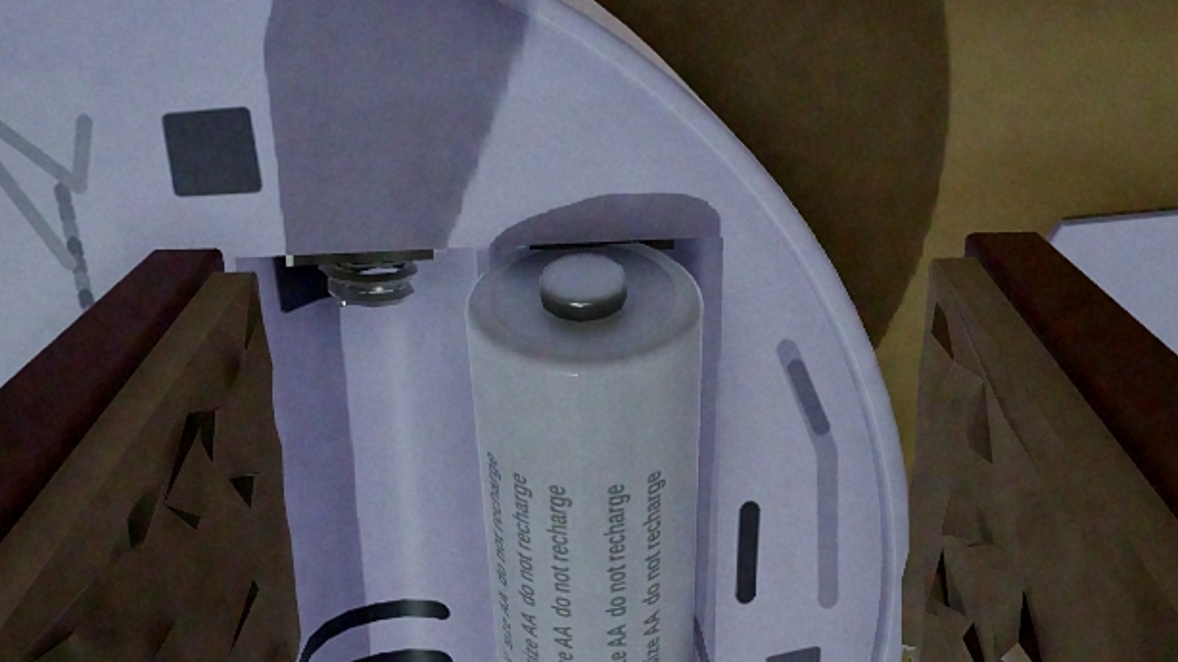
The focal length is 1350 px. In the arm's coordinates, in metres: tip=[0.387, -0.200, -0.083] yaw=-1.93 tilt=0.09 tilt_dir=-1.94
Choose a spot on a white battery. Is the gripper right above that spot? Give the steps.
White battery: at (589, 628)
Where the gripper would land: (586, 411)
Offset right in the image ≈ 0.000 m
Offset up in the image ≈ -0.017 m
Image right, in the arm's axes = (cos(yaw), sin(yaw)) = (cos(-1.93), sin(-1.93)) = (-0.352, -0.936)
Image up, in the arm's axes = (-sin(yaw), cos(yaw)) = (0.936, -0.352)
Move = offset right × image right + offset up × image up = 0.000 × (-0.352, -0.936) + (-0.017) × (0.936, -0.352) = (-0.016, 0.006) m
Goal = tip + move = (0.387, -0.200) + (-0.016, 0.006) = (0.371, -0.194) m
Length of the move = √((-0.016)² + 0.006²) = 0.017 m
Lined up (within 0.02 m)? 0.017 < 0.02, so yes
